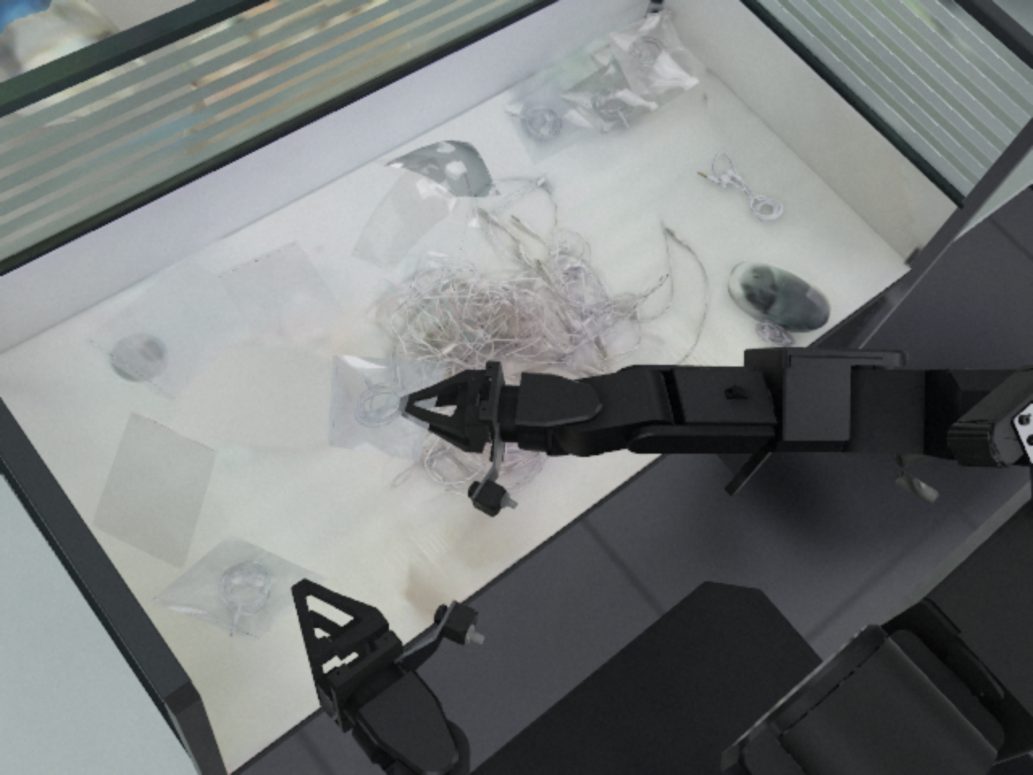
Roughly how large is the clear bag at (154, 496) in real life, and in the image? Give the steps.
True size ~ 12.9 cm
Edge pixels: (136, 548), (177, 433)
Size in the image = sqrt((177 - 136)**2 + (548 - 433)**2) = 122 px
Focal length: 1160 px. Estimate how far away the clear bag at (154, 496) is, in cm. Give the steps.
Distance from the camera = focal length * true size / size in the image = 1160 * 12.9 / 122 = 122.7 cm
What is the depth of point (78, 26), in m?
1.38
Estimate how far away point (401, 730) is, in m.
0.89
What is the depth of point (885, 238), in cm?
149.1
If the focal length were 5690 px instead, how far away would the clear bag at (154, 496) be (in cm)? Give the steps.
Distance from the camera = focal length * true size / size in the image = 5690 * 12.9 / 122 = 601.6 cm
